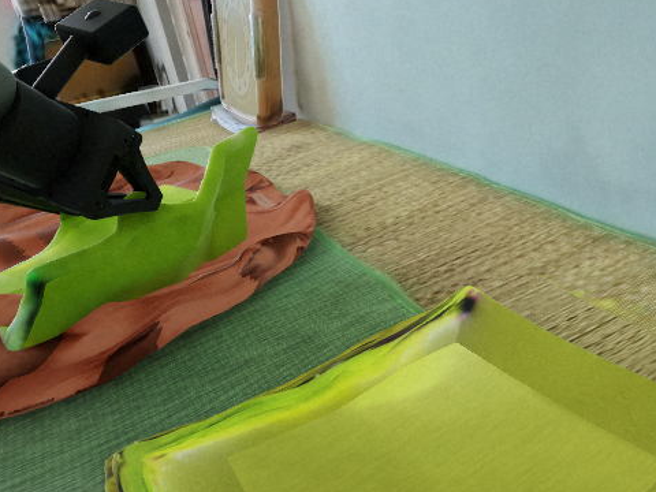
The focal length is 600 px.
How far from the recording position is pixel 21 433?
458mm

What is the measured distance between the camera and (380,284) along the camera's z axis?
565mm

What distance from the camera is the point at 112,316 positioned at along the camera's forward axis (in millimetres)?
505

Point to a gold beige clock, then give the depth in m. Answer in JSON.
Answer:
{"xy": [256, 51], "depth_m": 1.153}

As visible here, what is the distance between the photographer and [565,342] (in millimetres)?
393

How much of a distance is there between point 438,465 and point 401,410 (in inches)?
2.23

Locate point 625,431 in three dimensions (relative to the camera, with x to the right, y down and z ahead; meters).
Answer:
(0.164, 0.102, 0.305)

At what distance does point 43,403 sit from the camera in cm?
48.4

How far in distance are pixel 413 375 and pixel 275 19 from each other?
919mm

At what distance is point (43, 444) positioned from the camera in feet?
1.45

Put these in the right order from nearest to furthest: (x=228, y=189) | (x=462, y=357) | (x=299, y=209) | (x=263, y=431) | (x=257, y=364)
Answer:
(x=263, y=431) < (x=462, y=357) < (x=257, y=364) < (x=228, y=189) < (x=299, y=209)

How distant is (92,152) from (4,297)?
7.42 inches

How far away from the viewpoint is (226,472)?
0.35 meters

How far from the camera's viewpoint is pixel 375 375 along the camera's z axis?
0.41 m

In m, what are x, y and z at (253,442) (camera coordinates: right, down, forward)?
(-0.045, 0.124, 0.368)

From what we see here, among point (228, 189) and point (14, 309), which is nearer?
point (14, 309)

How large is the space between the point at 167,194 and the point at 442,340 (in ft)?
1.35

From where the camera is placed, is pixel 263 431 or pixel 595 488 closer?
pixel 595 488
